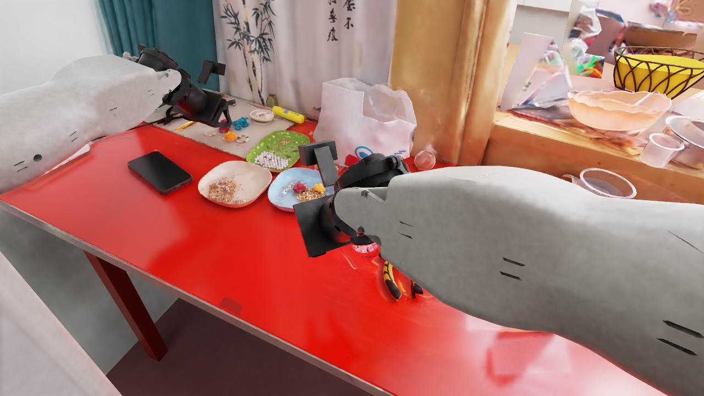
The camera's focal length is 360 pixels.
> I'd like the real length of the small translucent container, please. Measure in centimetres.
~6.7 centimetres
> How far back from the lens is the small translucent container? Measure in centimetres.
~67.1 centimetres
> If I'm looking through this camera, how far away is the black phone? Measure in centimetres.
~76.1 centimetres
